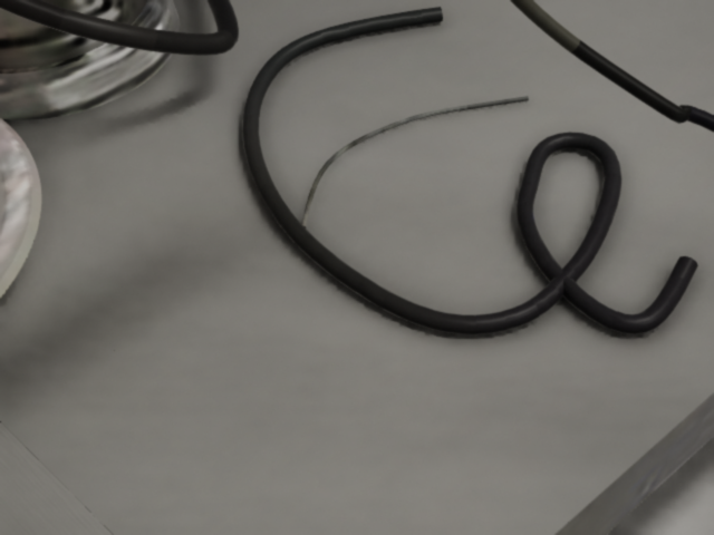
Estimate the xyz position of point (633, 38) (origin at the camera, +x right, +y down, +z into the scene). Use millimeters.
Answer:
(162, -135, 830)

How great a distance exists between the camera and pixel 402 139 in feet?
2.54

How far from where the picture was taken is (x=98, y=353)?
67.0 cm

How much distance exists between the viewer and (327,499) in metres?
0.60

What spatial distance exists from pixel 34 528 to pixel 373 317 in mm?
187

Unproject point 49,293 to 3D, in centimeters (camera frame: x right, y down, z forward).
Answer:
(-15.3, 1.3, 70.0)

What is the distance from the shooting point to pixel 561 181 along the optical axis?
2.435 ft

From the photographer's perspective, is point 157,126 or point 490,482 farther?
point 157,126

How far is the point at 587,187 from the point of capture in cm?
73.8

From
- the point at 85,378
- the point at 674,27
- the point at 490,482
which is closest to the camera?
the point at 490,482

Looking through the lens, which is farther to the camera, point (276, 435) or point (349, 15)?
point (349, 15)

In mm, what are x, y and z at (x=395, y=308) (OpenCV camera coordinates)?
(18, 19, 671)

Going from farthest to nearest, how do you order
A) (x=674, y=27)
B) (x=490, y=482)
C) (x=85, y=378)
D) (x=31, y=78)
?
(x=674, y=27), (x=31, y=78), (x=85, y=378), (x=490, y=482)

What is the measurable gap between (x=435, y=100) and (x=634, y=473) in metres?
0.27

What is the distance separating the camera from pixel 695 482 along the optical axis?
2.735 ft

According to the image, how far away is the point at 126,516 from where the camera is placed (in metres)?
0.60

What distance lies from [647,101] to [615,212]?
0.796ft

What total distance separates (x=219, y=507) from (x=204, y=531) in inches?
0.51

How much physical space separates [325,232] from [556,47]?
0.20 metres

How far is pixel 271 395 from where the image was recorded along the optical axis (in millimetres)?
646

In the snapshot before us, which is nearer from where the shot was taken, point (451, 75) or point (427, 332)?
point (427, 332)

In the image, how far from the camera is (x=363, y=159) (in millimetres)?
762

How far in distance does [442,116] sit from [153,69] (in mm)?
173
